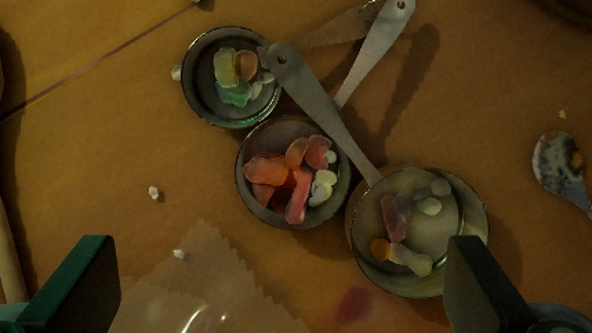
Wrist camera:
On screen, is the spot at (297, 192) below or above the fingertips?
above
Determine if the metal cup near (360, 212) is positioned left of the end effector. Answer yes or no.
no
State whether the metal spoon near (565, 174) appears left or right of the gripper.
right
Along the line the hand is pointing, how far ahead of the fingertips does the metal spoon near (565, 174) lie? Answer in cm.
20 cm
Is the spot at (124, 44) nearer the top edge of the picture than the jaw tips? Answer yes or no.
yes
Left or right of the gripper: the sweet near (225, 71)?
left
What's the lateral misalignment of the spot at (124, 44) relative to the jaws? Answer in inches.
4 in to the left
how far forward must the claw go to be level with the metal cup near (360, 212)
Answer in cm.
19 cm
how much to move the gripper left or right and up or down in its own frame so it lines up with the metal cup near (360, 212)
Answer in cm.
5 cm to the right; 8 cm down
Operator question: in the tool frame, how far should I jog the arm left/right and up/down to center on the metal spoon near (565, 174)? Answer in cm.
19 cm to the right; 6 cm down
